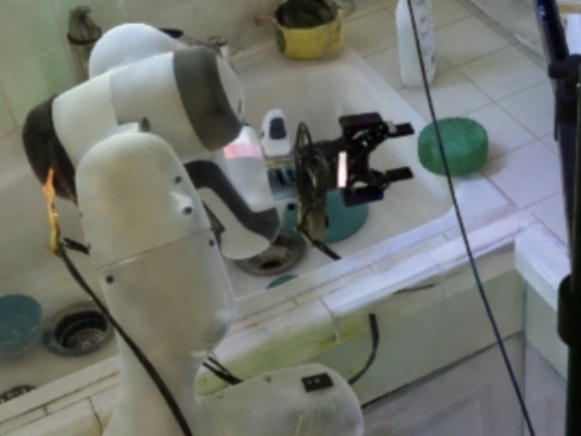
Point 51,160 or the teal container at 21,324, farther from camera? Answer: Farther: the teal container at 21,324
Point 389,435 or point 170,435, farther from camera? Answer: Farther: point 389,435
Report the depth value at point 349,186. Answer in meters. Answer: 1.64 meters from the camera.
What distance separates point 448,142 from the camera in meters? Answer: It's about 1.63 meters away.
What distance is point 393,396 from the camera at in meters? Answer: That's 1.63 meters.
